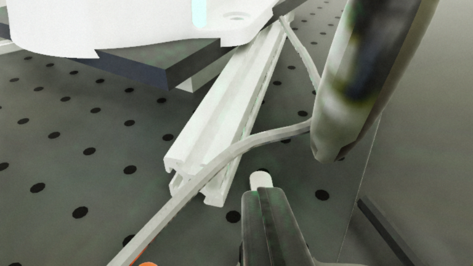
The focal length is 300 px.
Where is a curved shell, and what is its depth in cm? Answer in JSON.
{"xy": [371, 25], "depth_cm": 6.3}
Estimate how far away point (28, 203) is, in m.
0.114
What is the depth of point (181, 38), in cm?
16.0
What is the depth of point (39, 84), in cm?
18.9
